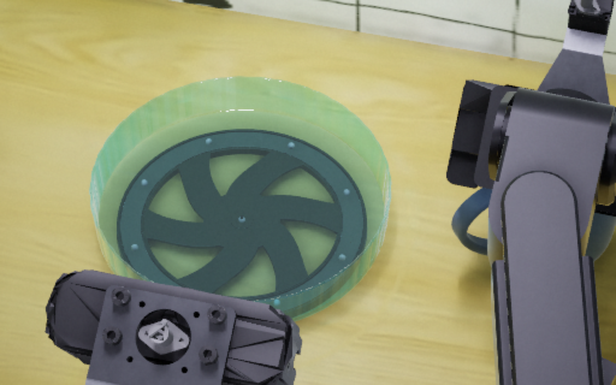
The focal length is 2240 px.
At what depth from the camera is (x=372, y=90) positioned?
1.653 meters

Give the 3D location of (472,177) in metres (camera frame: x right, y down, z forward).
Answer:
(0.105, -0.010, 1.430)

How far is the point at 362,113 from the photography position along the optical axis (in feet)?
5.374

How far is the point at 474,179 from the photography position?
1.400 metres

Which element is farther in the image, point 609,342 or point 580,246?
point 609,342

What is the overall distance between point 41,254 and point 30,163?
8.6 centimetres

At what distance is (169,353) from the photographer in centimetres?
83.3

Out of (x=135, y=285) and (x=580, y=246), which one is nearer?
(x=135, y=285)

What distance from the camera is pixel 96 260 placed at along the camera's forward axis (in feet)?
5.076

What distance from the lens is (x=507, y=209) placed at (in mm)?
1255

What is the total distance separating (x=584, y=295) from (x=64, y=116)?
0.534 meters

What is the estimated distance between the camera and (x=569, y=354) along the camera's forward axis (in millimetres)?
1218

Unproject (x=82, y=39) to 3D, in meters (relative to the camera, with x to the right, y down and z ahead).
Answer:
(-0.170, -0.116, 1.688)

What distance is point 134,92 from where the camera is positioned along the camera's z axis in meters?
1.652

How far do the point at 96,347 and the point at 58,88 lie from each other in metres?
0.839

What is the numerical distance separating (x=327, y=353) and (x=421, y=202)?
0.148 metres

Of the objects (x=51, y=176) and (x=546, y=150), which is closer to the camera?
(x=546, y=150)

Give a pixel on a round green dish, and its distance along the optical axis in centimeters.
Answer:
(294, 190), 156.9 centimeters
